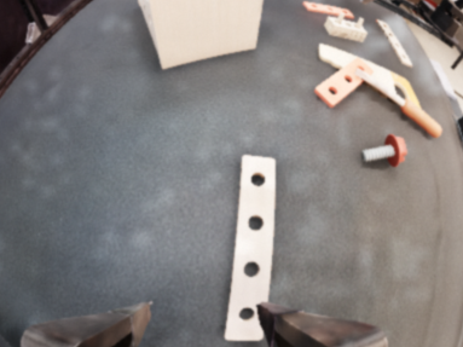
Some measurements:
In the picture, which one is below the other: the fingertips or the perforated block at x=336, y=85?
The fingertips.
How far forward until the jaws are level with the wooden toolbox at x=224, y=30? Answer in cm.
11 centimeters.
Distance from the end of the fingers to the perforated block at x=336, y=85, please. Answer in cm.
26 centimeters.
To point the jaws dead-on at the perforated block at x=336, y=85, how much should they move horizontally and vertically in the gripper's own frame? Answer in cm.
15 centimeters to the right, 17 centimeters up.
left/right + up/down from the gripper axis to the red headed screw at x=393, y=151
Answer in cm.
19 centimeters to the right, 9 centimeters up.
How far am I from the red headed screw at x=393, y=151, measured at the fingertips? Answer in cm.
22 centimeters.
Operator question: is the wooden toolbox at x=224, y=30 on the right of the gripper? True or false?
True.
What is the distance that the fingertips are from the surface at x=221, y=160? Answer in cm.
12 centimeters.
